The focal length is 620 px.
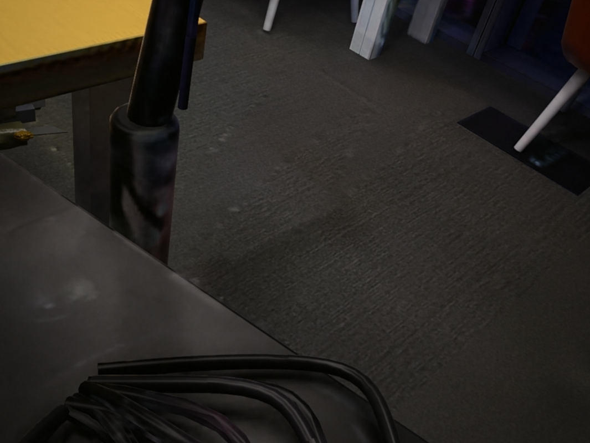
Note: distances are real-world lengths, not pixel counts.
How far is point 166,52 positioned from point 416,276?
1276 mm

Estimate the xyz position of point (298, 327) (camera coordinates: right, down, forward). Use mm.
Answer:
(8, 216, 1268)

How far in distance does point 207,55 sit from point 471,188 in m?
0.976

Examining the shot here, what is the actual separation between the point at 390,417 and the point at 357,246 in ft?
4.234

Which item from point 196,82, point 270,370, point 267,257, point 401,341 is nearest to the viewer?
point 270,370

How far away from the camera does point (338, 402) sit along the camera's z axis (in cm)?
23.0

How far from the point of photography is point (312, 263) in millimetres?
1420

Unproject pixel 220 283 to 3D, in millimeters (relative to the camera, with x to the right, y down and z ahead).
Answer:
(-160, 131, 1317)

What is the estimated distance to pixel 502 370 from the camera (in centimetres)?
129.1

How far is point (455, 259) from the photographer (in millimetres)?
1532

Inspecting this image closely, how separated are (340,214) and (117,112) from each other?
1328 millimetres

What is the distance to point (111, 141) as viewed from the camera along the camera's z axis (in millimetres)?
264

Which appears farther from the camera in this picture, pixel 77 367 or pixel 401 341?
pixel 401 341

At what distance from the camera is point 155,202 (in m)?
0.279

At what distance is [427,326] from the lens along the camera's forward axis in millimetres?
1342

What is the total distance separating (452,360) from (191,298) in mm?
1122

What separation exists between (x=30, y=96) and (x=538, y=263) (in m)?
1.403

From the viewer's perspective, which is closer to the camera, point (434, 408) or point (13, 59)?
point (13, 59)

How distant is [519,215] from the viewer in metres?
1.731

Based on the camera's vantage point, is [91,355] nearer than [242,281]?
Yes

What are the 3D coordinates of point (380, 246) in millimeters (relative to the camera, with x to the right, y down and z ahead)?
(207, 60, 1512)

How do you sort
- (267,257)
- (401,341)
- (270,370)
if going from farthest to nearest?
1. (267,257)
2. (401,341)
3. (270,370)

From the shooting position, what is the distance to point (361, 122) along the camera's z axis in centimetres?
194.8
